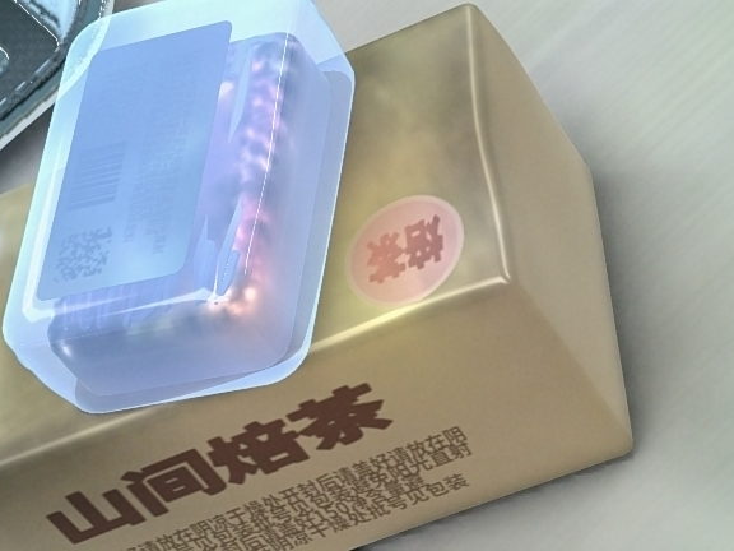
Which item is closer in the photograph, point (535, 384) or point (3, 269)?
point (535, 384)

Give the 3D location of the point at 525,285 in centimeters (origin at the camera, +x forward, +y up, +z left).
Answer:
(59.6, -0.2, -3.2)

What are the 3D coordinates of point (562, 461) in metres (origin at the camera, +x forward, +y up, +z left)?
(0.634, -0.040, -0.043)

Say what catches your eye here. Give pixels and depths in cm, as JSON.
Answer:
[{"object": "translucent plastic case", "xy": [193, 98], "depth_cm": 61.2}]

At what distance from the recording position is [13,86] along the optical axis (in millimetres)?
803

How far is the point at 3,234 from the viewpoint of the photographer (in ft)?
2.18

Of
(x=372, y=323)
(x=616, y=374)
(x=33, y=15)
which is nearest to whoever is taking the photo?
(x=372, y=323)

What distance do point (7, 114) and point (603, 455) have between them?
0.22m

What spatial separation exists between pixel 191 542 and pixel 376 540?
0.136 ft

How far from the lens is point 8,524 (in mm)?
632

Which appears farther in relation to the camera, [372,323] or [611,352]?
[611,352]

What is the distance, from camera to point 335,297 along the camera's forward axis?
60.7 centimetres

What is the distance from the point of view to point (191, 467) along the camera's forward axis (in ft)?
2.05

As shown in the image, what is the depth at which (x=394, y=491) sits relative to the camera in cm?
63.7

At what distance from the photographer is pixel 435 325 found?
23.61 inches

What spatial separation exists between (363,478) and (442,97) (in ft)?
0.28

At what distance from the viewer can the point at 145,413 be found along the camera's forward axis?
61.3cm

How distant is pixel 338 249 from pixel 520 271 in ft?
0.14
